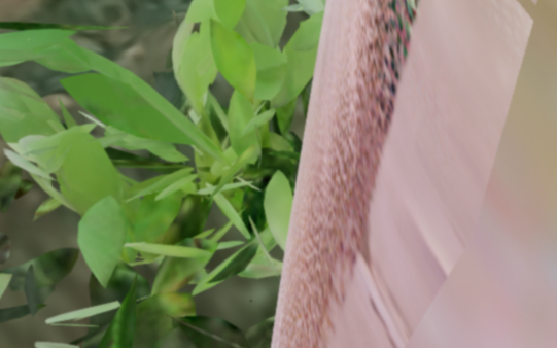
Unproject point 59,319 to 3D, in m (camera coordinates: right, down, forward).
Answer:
(-0.047, 0.031, 0.470)

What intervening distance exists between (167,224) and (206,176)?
0.061ft

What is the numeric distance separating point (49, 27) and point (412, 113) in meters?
0.24

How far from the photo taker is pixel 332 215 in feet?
0.78

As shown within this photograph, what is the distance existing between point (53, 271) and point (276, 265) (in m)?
0.05

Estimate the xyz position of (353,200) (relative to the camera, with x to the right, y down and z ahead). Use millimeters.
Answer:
(8, 3, 227)

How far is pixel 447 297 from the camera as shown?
0.21 metres

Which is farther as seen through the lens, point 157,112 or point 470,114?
point 157,112

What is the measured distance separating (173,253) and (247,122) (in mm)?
34

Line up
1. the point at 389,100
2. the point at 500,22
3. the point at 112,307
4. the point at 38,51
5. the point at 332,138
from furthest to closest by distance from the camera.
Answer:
1. the point at 112,307
2. the point at 38,51
3. the point at 332,138
4. the point at 389,100
5. the point at 500,22

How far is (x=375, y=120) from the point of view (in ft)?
0.71

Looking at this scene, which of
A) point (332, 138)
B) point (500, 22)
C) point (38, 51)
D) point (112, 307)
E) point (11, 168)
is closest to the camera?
point (500, 22)

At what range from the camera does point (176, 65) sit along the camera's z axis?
52.8 cm

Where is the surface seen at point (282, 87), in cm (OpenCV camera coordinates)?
(0.1, -1.9, 48.0)

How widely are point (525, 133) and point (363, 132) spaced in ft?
0.13

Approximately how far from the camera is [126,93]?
446 mm

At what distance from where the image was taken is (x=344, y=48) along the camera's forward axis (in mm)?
228

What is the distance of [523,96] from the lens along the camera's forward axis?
18.2 cm

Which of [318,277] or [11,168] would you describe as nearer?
[318,277]

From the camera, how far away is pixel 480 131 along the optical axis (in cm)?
19.1

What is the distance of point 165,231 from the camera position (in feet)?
1.71

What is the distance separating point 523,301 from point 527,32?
0.03m

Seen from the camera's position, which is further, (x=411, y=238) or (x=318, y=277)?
(x=318, y=277)
